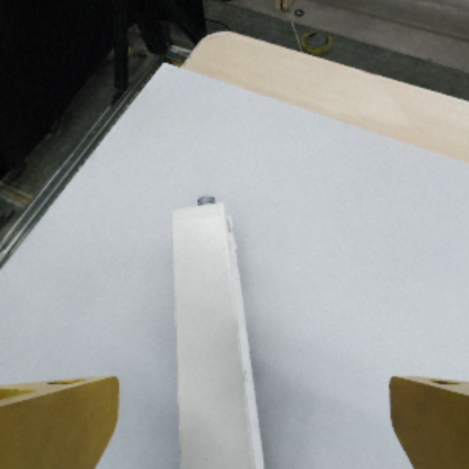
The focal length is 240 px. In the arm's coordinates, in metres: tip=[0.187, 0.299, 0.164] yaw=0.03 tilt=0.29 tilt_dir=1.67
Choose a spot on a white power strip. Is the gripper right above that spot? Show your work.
White power strip: pixel (217, 444)
Spot straight below the gripper: (254, 346)
Gap right in the image: about -0.014 m
Gap up in the image: about -0.024 m
Image right, in the arm's axes = (cos(yaw), sin(yaw)) = (cos(0.03), sin(0.03)) = (1.000, 0.030)
Image up, in the arm's axes = (-sin(yaw), cos(yaw)) = (-0.030, 1.000)
Move = gap right * image right + gap up * image up = -0.014 * (1.000, 0.030) + (-0.024) * (-0.030, 1.000) = (-0.013, -0.024) m
Target = tip + move = (0.187, 0.299) + (-0.013, -0.024) = (0.174, 0.275) m
Distance to move = sqrt((-0.013)^2 + (-0.024)^2) = 0.027 m
Lined up (within 0.02 m)? 0.027 >= 0.02, so no
